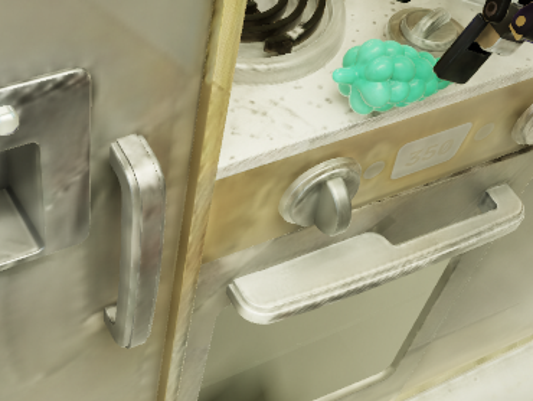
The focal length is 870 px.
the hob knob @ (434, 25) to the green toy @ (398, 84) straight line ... 8 centimetres
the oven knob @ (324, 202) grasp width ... 3 centimetres
